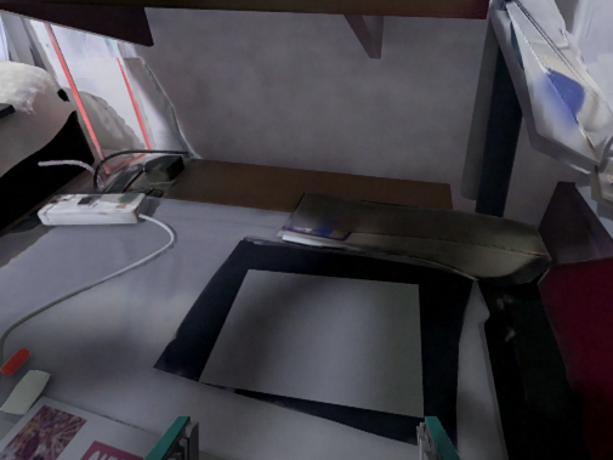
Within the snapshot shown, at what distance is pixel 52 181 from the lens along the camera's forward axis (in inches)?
24.99

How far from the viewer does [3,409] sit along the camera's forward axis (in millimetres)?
374

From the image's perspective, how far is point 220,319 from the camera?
0.429 m

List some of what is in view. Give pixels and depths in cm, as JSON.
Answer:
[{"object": "black flat rectangle", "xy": [435, 329], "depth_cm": 40.1}, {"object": "white power strip", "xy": [124, 208], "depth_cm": 56.4}]

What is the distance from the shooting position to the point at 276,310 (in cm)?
43.0

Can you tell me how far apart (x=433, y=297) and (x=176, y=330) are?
0.950 ft

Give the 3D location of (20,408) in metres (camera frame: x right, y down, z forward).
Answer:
(-0.252, 0.155, 0.372)

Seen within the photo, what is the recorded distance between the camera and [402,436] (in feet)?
1.074

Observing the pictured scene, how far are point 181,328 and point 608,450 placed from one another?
1.291 ft

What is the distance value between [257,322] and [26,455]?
21.1cm

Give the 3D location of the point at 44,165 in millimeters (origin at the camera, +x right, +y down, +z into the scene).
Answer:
(-405, -110, 615)

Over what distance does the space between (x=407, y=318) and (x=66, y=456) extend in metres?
0.327

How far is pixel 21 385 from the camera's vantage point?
38.4 cm

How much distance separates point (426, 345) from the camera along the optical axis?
388 mm

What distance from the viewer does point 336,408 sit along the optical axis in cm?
34.9
